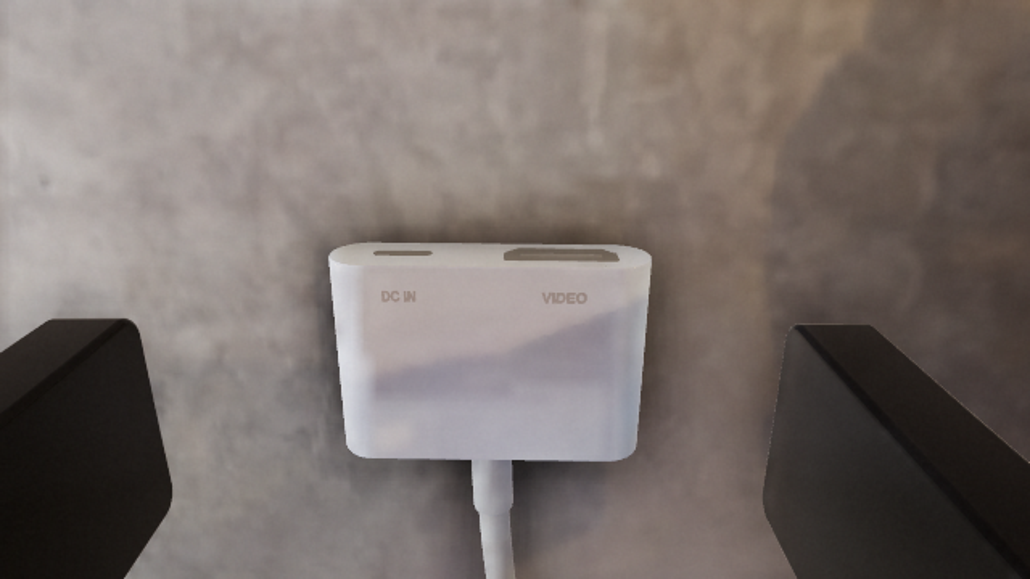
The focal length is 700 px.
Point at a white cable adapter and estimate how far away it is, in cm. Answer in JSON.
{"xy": [517, 388], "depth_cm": 8.4}
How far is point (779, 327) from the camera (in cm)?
9.1
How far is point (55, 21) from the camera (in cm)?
7.8
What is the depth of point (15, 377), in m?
0.05
